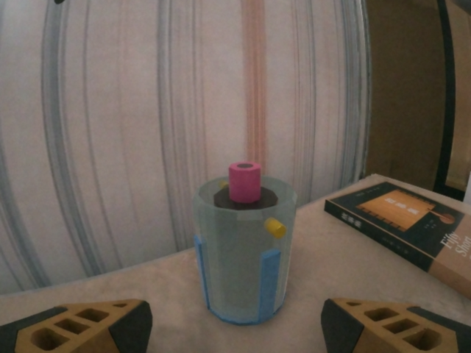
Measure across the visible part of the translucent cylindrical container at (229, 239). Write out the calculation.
True size ≈ 4.8 cm
Opposite edges: (195, 251), (291, 249)
Size in the image = √((291 − 195)² + (251 − 249)²) = 96 px
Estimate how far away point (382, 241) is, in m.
0.170
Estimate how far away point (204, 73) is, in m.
0.223
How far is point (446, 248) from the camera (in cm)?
12.5
